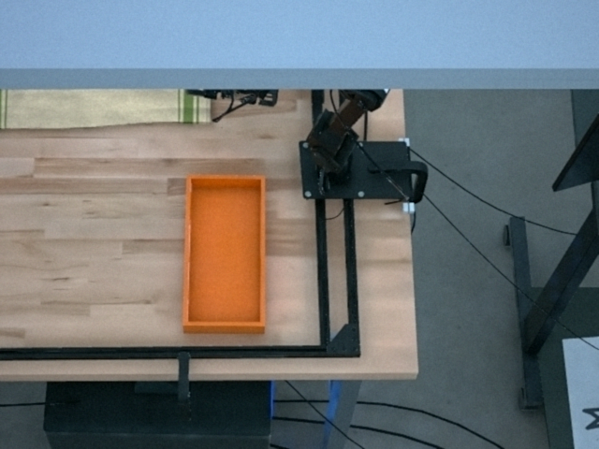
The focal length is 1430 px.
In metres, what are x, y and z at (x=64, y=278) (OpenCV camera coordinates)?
(-0.447, 0.102, 2.725)

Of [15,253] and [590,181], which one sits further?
[15,253]

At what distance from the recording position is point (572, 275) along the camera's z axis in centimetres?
305.5

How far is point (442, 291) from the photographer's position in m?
3.65

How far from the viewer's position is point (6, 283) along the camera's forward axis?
2715 mm

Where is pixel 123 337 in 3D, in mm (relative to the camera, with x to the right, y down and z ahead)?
(-330, 211, 2681)

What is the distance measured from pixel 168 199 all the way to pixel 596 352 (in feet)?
4.11

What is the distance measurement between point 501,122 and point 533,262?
415 millimetres

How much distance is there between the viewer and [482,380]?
11.679 ft

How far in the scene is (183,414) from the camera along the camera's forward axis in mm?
2677

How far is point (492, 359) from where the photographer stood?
3584 mm

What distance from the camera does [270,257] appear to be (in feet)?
9.06

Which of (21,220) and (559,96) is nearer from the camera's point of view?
(21,220)

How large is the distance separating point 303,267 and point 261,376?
0.23 m

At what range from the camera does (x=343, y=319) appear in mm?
2717

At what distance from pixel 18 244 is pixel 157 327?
31.9 centimetres

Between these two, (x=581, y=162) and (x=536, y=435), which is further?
(x=536, y=435)
